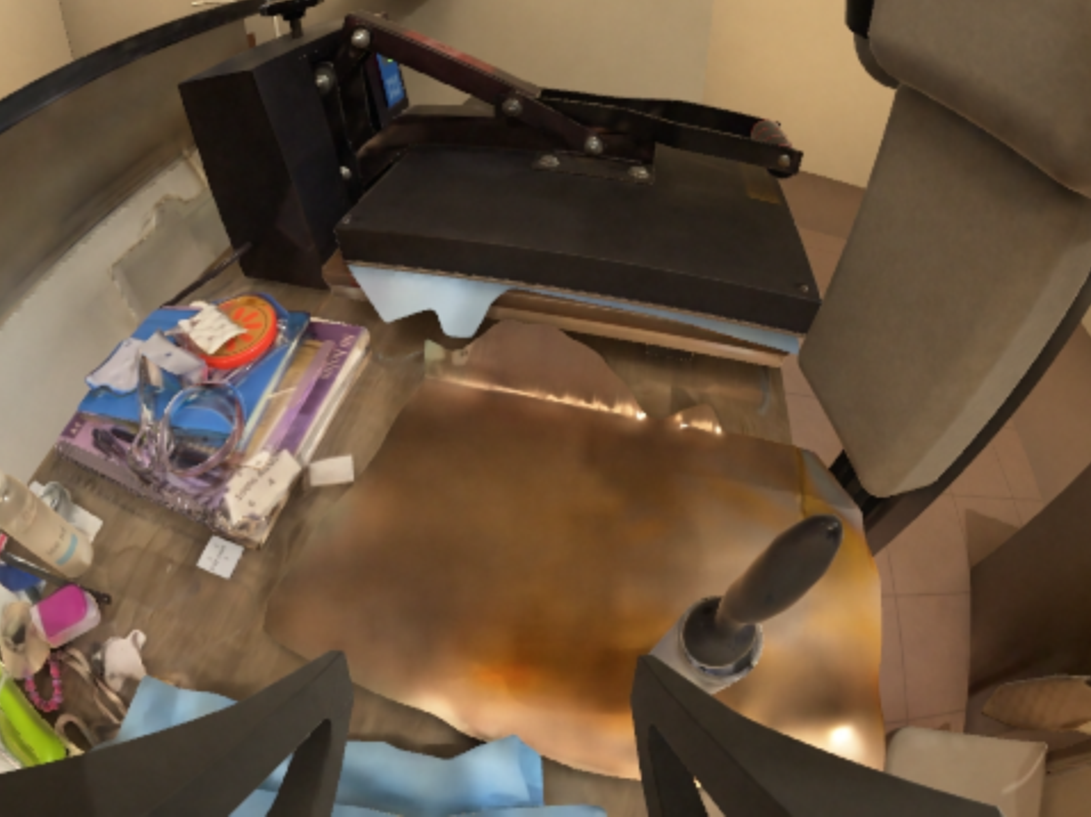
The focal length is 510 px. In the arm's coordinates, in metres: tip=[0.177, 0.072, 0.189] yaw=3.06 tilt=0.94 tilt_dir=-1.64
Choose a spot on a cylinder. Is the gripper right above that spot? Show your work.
Cylinder: at (784, 571)
Going straight down, the gripper lands at: (505, 737)
Offset right in the picture ≈ 0.080 m
Offset up in the picture ≈ 0.027 m
Picture right, in the arm's axes = (cos(yaw), sin(yaw)) = (cos(3.06), sin(3.06)) = (-0.997, 0.082)
Picture up, in the arm's axes = (-sin(yaw), cos(yaw)) = (-0.082, -0.997)
Move = offset right × picture right + offset up × picture up = 0.080 × (-0.997, 0.082) + 0.027 × (-0.082, -0.997) = (-0.082, -0.020) m
Goal = tip + move = (0.177, 0.072) + (-0.082, -0.020) = (0.095, 0.052) m
Length of the move = √((-0.082)² + (-0.020)²) = 0.084 m
Lined up (within 0.02 m)? 0.084 ≥ 0.02, so no
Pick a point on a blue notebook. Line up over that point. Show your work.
Blue notebook: at (197, 421)
Going straight down, the gripper lands at: (505, 737)
Offset right in the picture ≈ -0.231 m
Offset up in the picture ≈ 0.188 m
Picture right, in the arm's axes = (cos(yaw), sin(yaw)) = (cos(3.06), sin(3.06)) = (-0.997, 0.082)
Picture up, in the arm's axes = (-sin(yaw), cos(yaw)) = (-0.082, -0.997)
Move = offset right × picture right + offset up × picture up = -0.231 × (-0.997, 0.082) + 0.188 × (-0.082, -0.997) = (0.215, -0.206) m
Goal = tip + move = (0.177, 0.072) + (0.215, -0.206) = (0.392, -0.134) m
Length of the move = √(0.215² + (-0.206)²) = 0.298 m
Lined up before the move (within 0.02 m)? 0.298 ≥ 0.02, so no
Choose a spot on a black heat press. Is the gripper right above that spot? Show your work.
Black heat press: at (642, 195)
Going straight down, the gripper lands at: (505, 737)
Offset right in the picture ≈ 0.115 m
Offset up in the picture ≈ 0.372 m
Picture right, in the arm's axes = (cos(yaw), sin(yaw)) = (cos(3.06), sin(3.06)) = (-0.997, 0.082)
Picture up, in the arm's axes = (-sin(yaw), cos(yaw)) = (-0.082, -0.997)
Move = offset right × picture right + offset up × picture up = 0.115 × (-0.997, 0.082) + 0.372 × (-0.082, -0.997) = (-0.145, -0.361) m
Goal = tip + move = (0.177, 0.072) + (-0.145, -0.361) = (0.032, -0.289) m
Length of the move = √((-0.145)² + (-0.361)²) = 0.389 m
Lined up (within 0.02 m)? 0.389 ≥ 0.02, so no
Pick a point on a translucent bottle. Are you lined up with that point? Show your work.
Translucent bottle: at (42, 523)
Going straight down, the gripper lands at: (505, 737)
Offset right in the picture ≈ -0.330 m
Offset up in the picture ≈ 0.075 m
Picture right, in the arm's axes = (cos(yaw), sin(yaw)) = (cos(3.06), sin(3.06)) = (-0.997, 0.082)
Picture up, in the arm's axes = (-sin(yaw), cos(yaw)) = (-0.082, -0.997)
Move = offset right × picture right + offset up × picture up = -0.330 × (-0.997, 0.082) + 0.075 × (-0.082, -0.997) = (0.323, -0.102) m
Goal = tip + move = (0.177, 0.072) + (0.323, -0.102) = (0.500, -0.030) m
Length of the move = √(0.323² + (-0.102)²) = 0.339 m
Lined up (within 0.02 m)? 0.339 ≥ 0.02, so no
